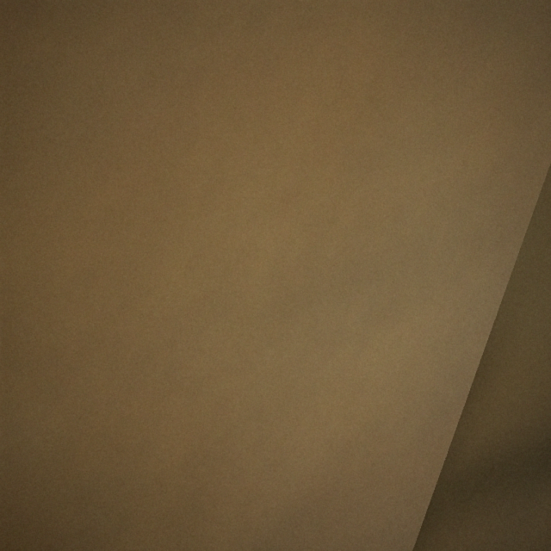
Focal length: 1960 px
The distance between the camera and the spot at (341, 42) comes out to 1.28 m.
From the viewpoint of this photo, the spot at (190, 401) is 1.38 m away.
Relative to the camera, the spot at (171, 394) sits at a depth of 1.36 m.
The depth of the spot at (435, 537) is 1.77 m.
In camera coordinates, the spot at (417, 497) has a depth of 1.69 m.
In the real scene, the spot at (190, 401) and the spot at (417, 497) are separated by 0.38 m, point to point.
